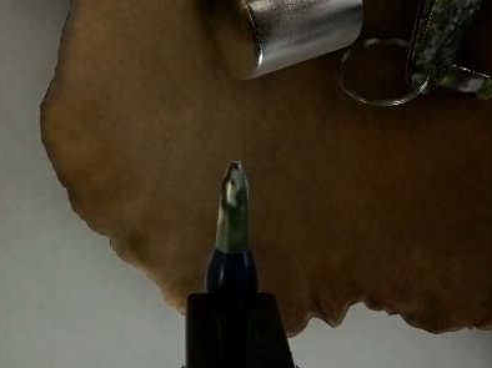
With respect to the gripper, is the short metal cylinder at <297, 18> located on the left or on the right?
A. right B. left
A.

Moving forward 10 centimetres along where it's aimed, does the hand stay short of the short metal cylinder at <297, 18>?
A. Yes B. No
B.

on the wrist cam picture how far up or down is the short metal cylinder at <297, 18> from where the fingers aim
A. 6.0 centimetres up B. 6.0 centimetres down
A.

